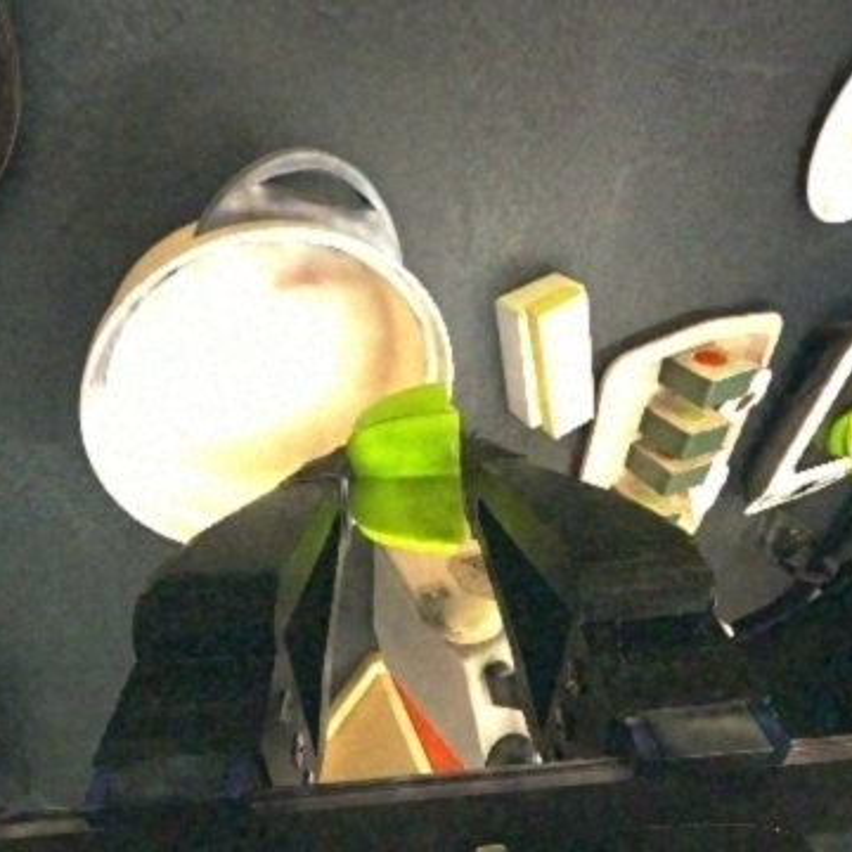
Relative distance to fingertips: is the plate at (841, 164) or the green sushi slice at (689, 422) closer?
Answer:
the green sushi slice
